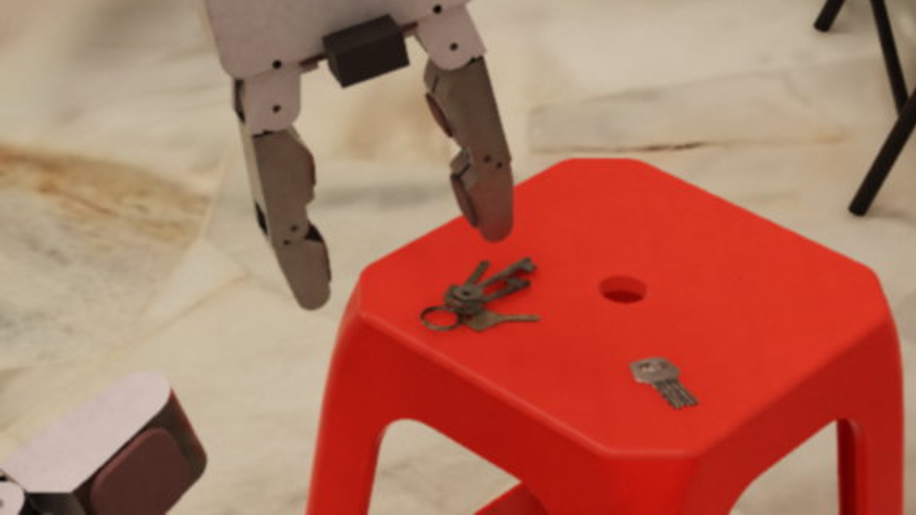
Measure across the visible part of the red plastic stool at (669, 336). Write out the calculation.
Real size ≈ 35.8 cm
Opposite edges: (335, 336), (898, 336)
Apparent size = 898 - 335 = 563 px
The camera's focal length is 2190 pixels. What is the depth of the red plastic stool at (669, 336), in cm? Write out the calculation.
Depth = focal length · real size / apparent size = 2190 · 35.8 / 563 = 139.3 cm
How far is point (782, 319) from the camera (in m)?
1.384
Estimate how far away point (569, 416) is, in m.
1.289
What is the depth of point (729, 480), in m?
1.308
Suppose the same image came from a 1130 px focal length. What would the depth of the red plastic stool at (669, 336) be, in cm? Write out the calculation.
Depth = focal length · real size / apparent size = 1130 · 35.8 / 563 = 71.9 cm
